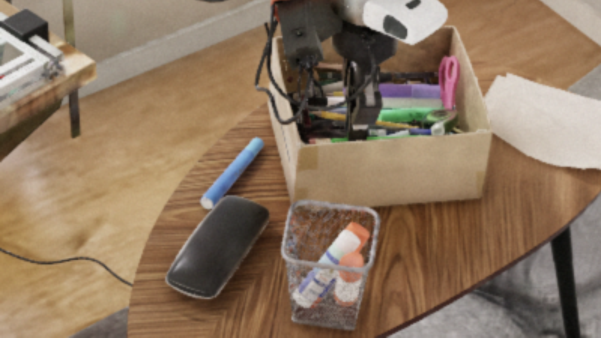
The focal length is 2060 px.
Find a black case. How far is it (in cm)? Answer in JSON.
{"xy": [247, 221], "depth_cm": 231.9}
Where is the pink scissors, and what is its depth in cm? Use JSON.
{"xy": [448, 90], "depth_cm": 249.8}
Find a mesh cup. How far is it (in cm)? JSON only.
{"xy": [347, 322], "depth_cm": 225.8}
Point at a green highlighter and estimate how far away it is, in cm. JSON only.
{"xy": [406, 114], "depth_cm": 247.1}
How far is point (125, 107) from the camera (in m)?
3.987
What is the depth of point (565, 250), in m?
2.614
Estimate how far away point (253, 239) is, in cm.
231.5
